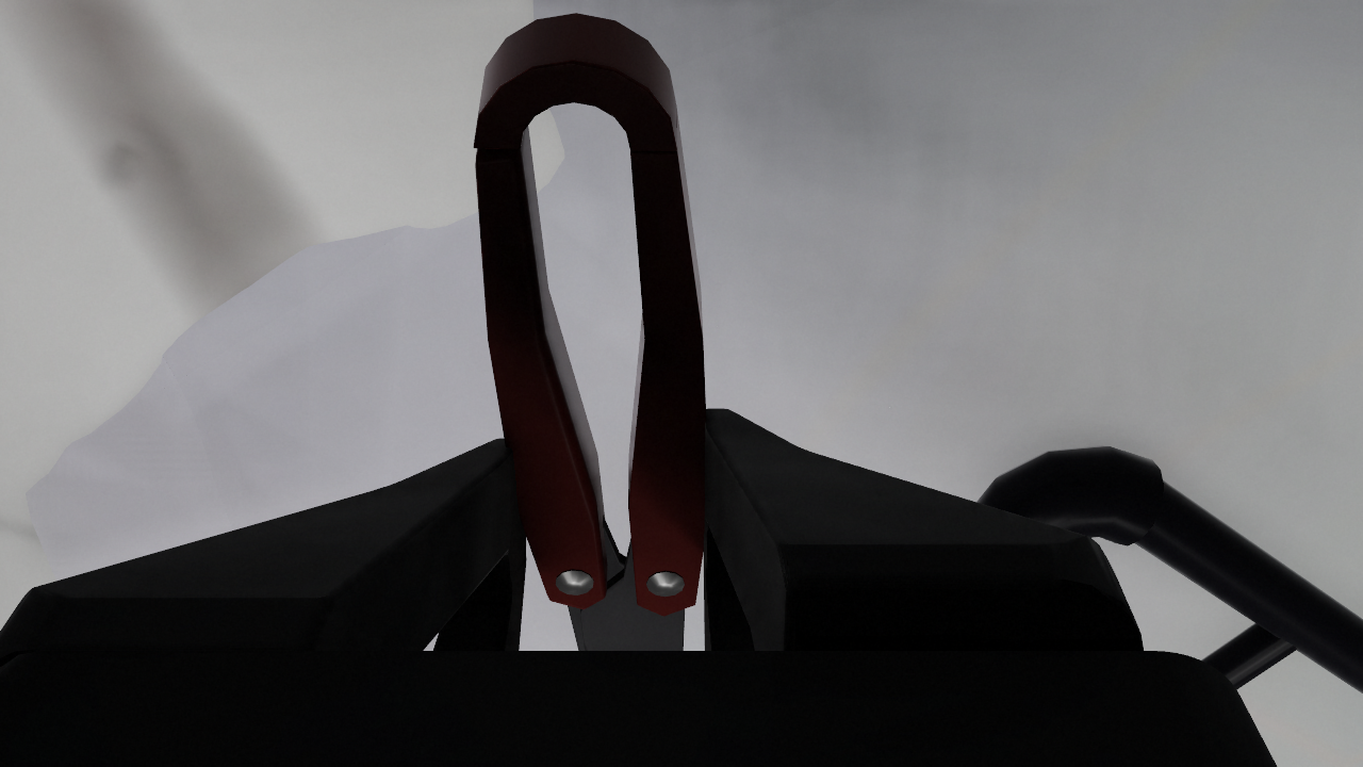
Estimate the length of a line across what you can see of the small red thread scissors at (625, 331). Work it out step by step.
Physical span: about 2.0 cm
Edge pixels: (487, 341), (702, 326)
Span in pixels = sqrt((702 - 487)^2 + (341 - 326)^2) = 216 px
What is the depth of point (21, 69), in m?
0.212
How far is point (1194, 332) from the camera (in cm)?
21.7
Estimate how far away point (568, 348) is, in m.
0.240
